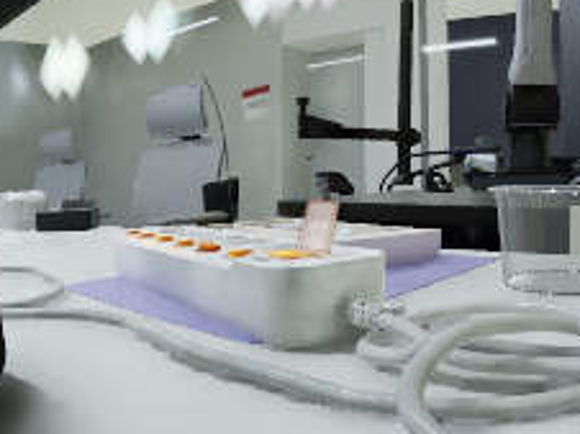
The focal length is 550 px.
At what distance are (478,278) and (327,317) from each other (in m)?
0.203

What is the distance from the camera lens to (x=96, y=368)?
0.799ft

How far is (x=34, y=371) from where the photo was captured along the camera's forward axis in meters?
0.238

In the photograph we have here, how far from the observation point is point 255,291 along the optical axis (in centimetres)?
26.9

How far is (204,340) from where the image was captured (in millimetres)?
287

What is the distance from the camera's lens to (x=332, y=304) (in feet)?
0.863

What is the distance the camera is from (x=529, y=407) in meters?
0.162

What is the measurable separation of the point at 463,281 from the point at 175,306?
219 millimetres

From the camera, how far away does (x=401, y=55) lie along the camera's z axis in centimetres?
113.9

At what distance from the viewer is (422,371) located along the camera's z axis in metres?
0.151

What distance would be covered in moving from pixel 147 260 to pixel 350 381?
23.4 centimetres

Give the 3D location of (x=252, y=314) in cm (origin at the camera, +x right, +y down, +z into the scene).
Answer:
(-2.0, 4.9, 27.5)

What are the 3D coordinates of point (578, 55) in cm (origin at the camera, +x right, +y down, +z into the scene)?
(106.5, -62.9, 179.3)
